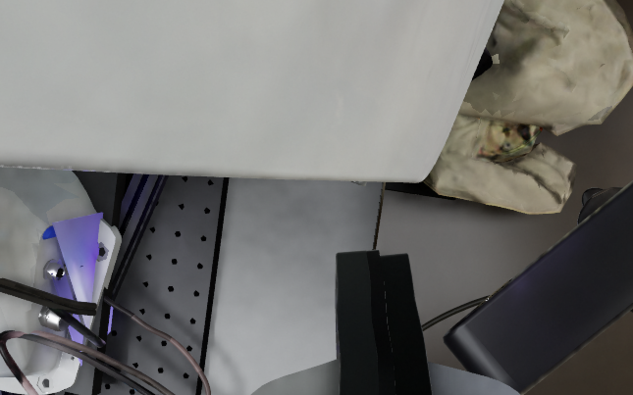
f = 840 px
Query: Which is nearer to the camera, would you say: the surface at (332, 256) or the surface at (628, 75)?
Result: the surface at (332, 256)
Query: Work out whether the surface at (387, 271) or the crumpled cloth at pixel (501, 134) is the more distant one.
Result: the crumpled cloth at pixel (501, 134)
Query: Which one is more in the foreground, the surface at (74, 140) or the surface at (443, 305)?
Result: the surface at (74, 140)
